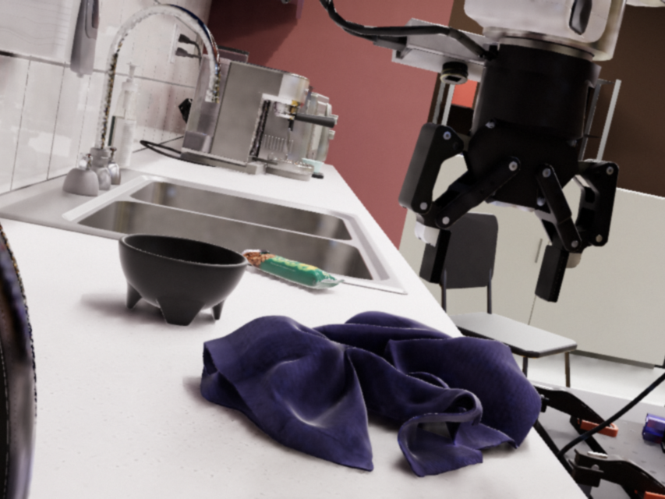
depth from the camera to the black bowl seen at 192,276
Approximately 77.6 cm

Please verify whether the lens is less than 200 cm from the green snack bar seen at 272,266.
Yes

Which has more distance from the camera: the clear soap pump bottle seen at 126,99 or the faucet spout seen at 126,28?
The clear soap pump bottle

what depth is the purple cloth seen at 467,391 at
Approximately 59.8 cm

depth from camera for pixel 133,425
Approximately 55.1 cm

